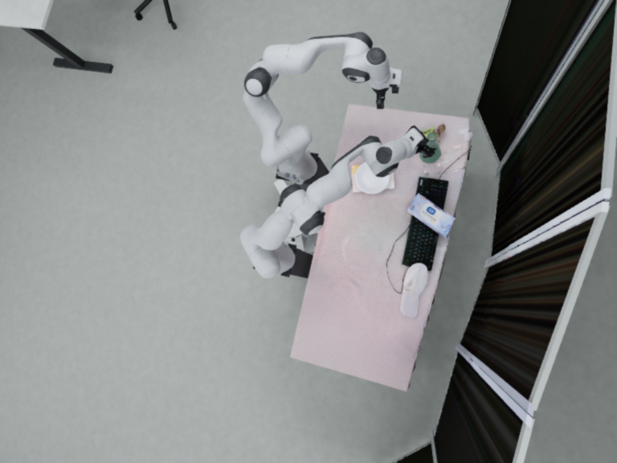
What distance is the point at (x=413, y=247) from the camera at, in cm? ~208 centimeters
If I'm looking through this camera, how far away is the white slipper at (x=418, y=270), in cm? ~205 centimeters
Distance to the point at (x=398, y=51) exceeds distance to the point at (x=492, y=316) by how much, in cm? ~116 centimeters
Quick check: how far is the black keyboard at (x=424, y=249) from the point at (x=565, y=23), in cm? ~105 centimeters
Estimate how far the point at (x=398, y=51) lies from the white slipper at (x=418, y=270) in the physical scene. I need it in cm. ~178 centimeters
I'd like the distance from the camera to the black keyboard at (x=424, y=249). I need it in cm. ~206 centimeters
